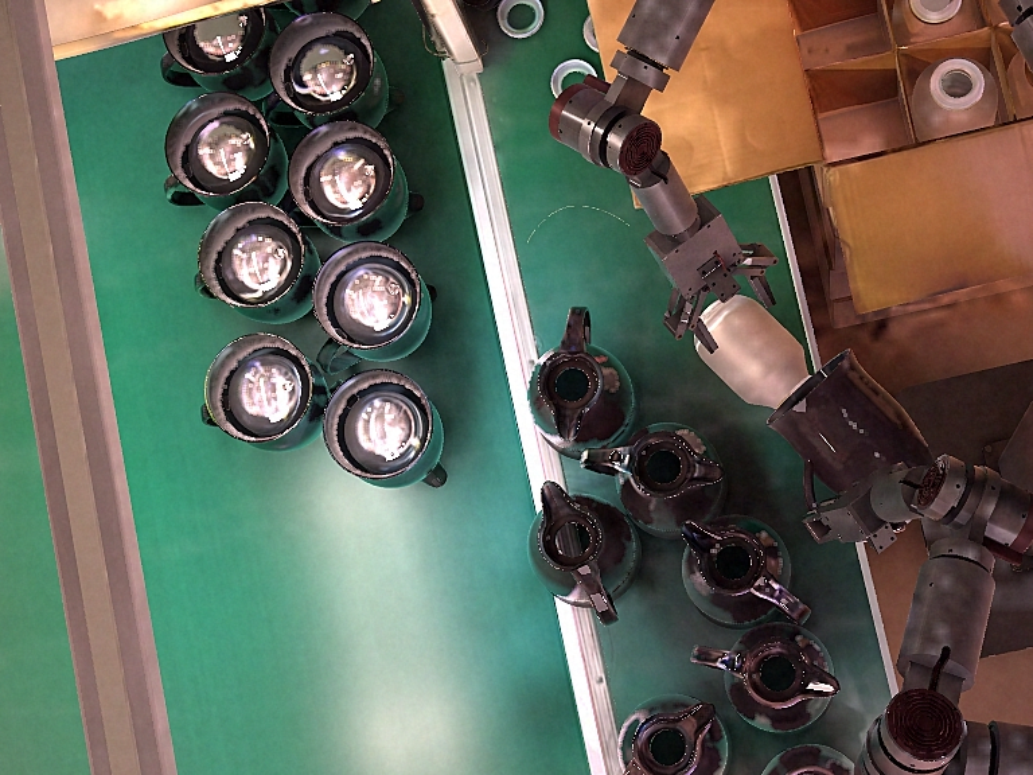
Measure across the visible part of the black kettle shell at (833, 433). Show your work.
True size ≈ 12.6 cm
Edge pixels: (797, 452), (898, 402)
Apparent size = sqrt((898 - 797)^2 + (452 - 402)^2) = 113 px
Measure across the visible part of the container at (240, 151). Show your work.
True size ≈ 14.9 cm
Edge pixels: (164, 151), (284, 151)
Apparent size = 284 - 164 = 120 px
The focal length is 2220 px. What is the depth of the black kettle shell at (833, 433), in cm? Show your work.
Distance = focal length * true size / apparent size = 2220 * 12.6 / 113 = 247.5 cm
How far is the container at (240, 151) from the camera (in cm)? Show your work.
Distance = focal length * true size / apparent size = 2220 * 14.9 / 120 = 275.6 cm
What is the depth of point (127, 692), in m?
1.968
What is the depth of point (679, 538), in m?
2.673
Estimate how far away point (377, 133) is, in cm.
262.1
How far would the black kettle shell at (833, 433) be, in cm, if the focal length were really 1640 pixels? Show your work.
Distance = focal length * true size / apparent size = 1640 * 12.6 / 113 = 182.9 cm
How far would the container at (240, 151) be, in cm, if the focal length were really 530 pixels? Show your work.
Distance = focal length * true size / apparent size = 530 * 14.9 / 120 = 65.8 cm
